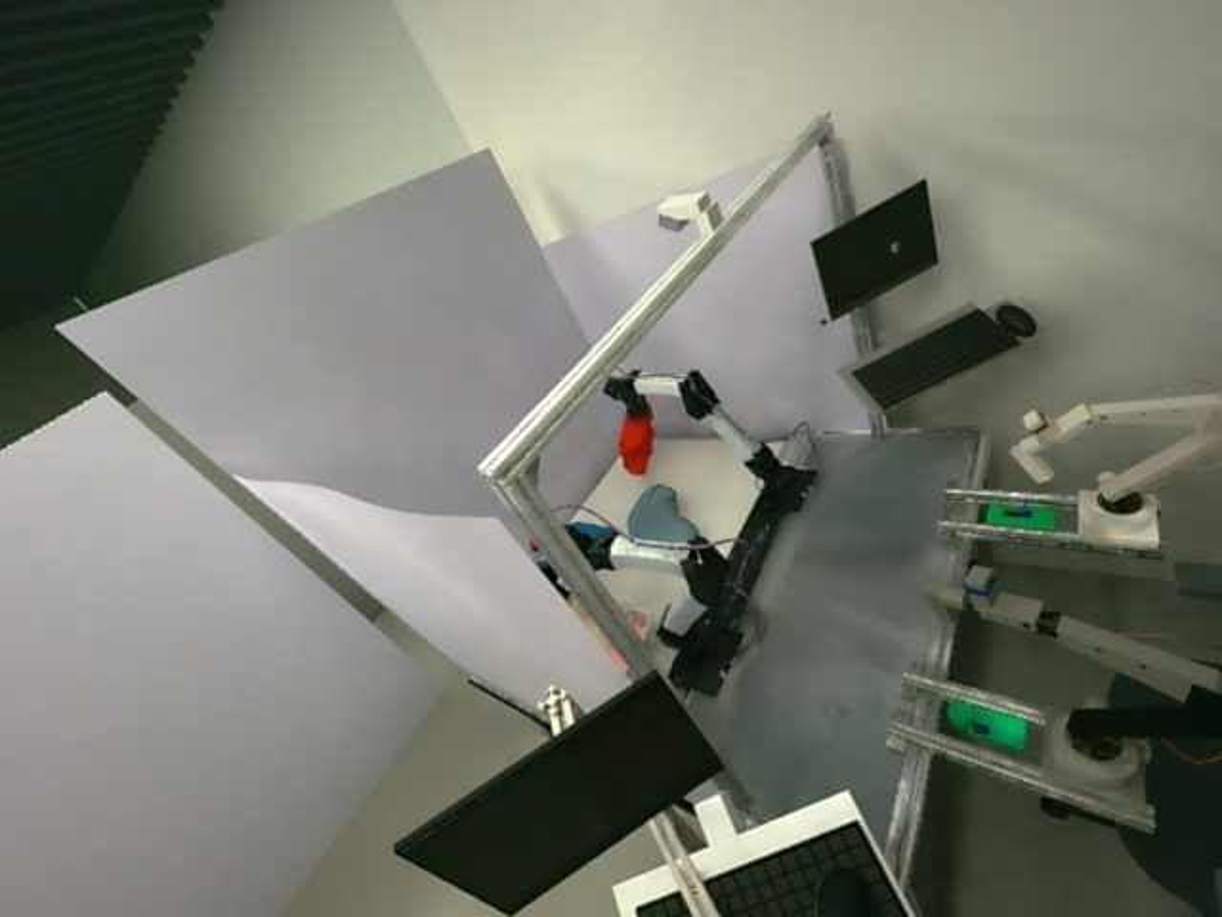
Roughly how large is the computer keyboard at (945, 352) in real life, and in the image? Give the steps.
Physical span ≈ 35.0 cm
Endpoints: (869, 391), (1000, 325)
Apparent span = √((1000 - 869)² + (391 - 325)²) = 147 px
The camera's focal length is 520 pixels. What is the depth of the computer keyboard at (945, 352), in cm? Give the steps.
Depth = focal length · physical span / apparent span = 520 · 35.0 / 147 = 123.8 cm
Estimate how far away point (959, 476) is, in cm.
141.1
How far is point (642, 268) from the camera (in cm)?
175.1
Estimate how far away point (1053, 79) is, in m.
1.05
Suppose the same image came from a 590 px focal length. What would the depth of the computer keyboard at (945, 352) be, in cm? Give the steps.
Depth = focal length · physical span / apparent span = 590 · 35.0 / 147 = 140.5 cm
